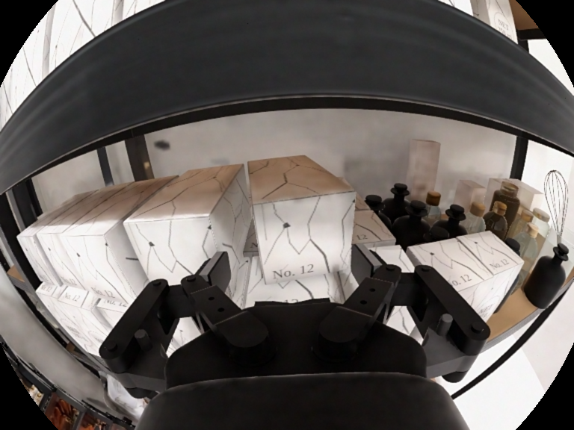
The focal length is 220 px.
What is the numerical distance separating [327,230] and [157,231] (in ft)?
0.418

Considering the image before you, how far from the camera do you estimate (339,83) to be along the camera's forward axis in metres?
0.062

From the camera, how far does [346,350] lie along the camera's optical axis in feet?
0.162

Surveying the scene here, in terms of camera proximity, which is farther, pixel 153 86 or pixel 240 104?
pixel 240 104

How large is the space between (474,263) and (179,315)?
0.859 ft

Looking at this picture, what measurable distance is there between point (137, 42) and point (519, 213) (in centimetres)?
77.5

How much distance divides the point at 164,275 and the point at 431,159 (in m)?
0.558

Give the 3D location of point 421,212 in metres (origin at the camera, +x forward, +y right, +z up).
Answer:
(0.345, 0.248, 0.005)

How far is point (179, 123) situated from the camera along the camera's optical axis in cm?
42.7

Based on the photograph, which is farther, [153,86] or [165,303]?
[165,303]

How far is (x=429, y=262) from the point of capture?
180mm

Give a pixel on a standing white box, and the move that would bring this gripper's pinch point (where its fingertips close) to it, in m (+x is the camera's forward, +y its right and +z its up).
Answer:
(74, 297), offset (-0.006, -0.240, -0.062)

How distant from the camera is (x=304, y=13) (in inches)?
1.98

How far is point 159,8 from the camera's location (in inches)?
1.76

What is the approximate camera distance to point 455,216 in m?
0.318

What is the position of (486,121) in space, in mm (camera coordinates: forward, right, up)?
(404, 595, 279)

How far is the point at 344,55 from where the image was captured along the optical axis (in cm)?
5.8

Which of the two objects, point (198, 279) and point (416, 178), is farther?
point (416, 178)
